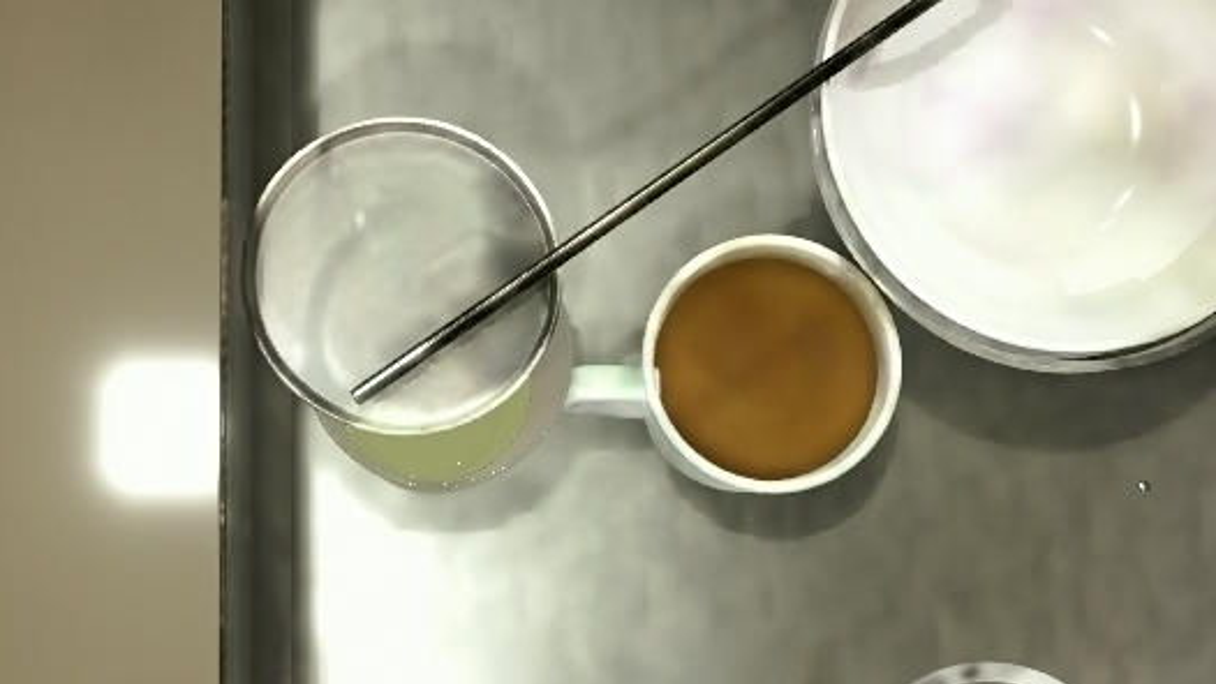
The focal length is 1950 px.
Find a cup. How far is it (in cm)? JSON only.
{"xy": [752, 403], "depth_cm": 67.3}
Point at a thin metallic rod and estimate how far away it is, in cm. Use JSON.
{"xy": [697, 162], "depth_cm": 60.4}
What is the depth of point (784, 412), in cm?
67.3
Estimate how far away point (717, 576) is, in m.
0.722
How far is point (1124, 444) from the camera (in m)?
0.734
